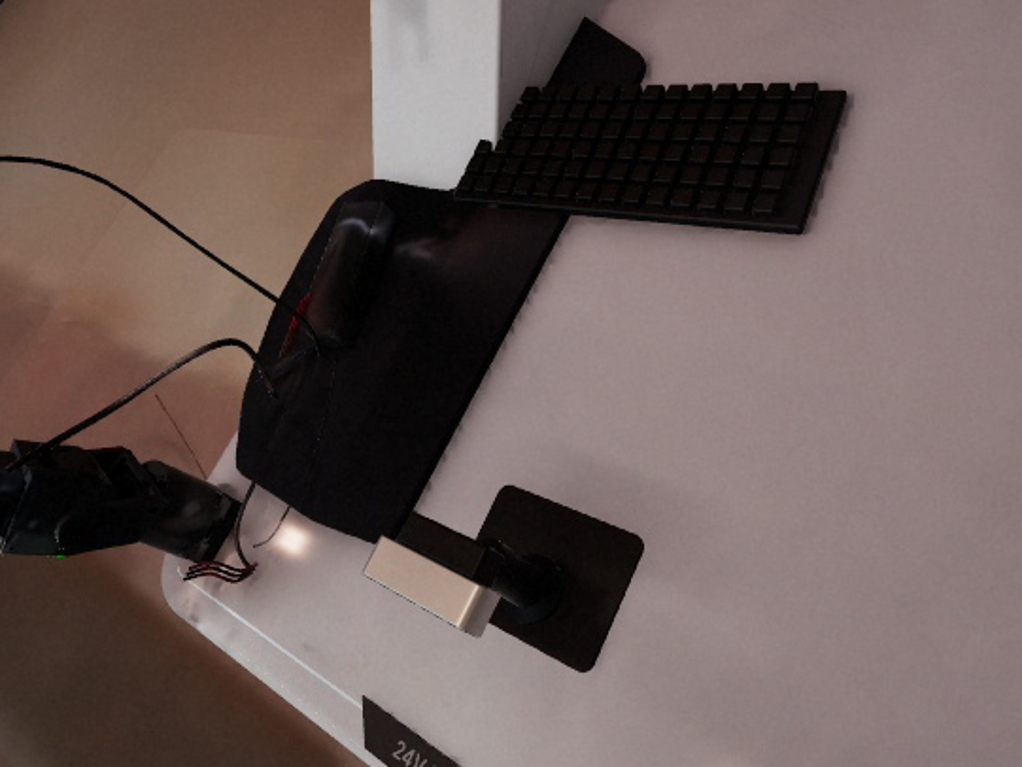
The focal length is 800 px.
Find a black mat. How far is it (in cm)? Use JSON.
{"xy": [461, 282], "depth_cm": 63.9}
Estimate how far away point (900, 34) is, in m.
0.560
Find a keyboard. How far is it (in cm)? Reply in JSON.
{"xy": [567, 170], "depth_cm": 61.7}
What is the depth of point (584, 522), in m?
0.497
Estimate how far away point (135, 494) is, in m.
0.598
